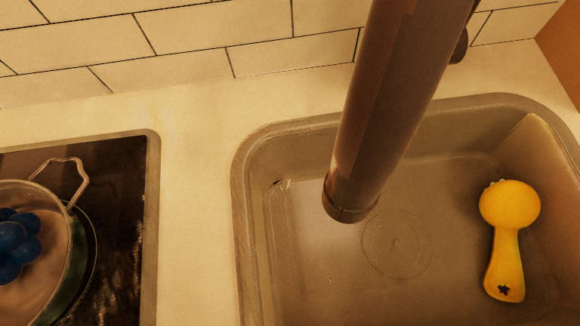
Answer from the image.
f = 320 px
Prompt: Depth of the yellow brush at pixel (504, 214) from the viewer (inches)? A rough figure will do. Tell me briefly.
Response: The depth of the yellow brush at pixel (504, 214) is 10 inches.

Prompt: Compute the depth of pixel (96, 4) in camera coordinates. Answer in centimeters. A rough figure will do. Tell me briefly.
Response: Pixel (96, 4) is at a depth of 19 centimeters.

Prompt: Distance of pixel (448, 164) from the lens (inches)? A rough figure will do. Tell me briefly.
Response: Relative to the camera, pixel (448, 164) sits at a depth of 12 inches.

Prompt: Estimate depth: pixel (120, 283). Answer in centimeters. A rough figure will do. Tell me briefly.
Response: Pixel (120, 283) sits 20 centimeters from the camera.

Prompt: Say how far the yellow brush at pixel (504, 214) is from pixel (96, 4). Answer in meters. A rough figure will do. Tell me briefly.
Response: The distance from the yellow brush at pixel (504, 214) to pixel (96, 4) is 0.32 meters.

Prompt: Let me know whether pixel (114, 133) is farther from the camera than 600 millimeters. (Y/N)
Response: N

